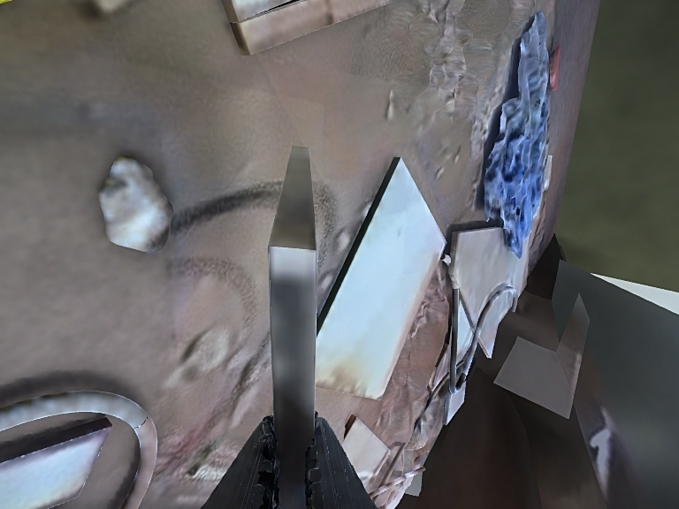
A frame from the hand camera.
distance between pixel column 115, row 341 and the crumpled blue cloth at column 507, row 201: 0.61 m
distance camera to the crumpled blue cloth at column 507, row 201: 0.65 m
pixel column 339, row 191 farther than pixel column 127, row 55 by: 0.15 m
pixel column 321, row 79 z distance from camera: 0.27 m
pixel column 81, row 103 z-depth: 0.16 m
